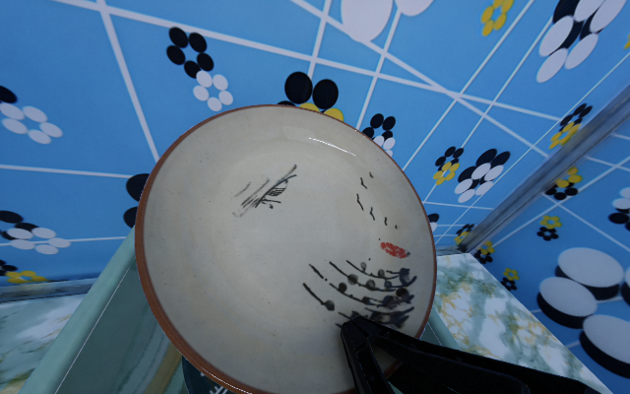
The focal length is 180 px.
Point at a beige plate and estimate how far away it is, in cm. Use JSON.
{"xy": [250, 265], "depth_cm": 10.7}
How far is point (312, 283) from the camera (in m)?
0.114
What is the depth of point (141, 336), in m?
0.147
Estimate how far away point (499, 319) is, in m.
0.385
